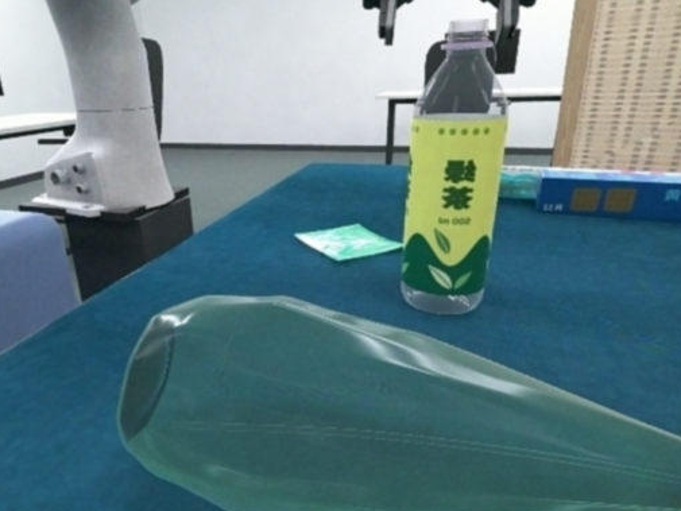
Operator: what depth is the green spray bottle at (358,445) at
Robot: Approximately 16.8 cm
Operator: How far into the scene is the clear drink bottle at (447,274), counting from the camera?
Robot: Approximately 37.7 cm
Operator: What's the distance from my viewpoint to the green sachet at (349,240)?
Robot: Approximately 55.2 cm
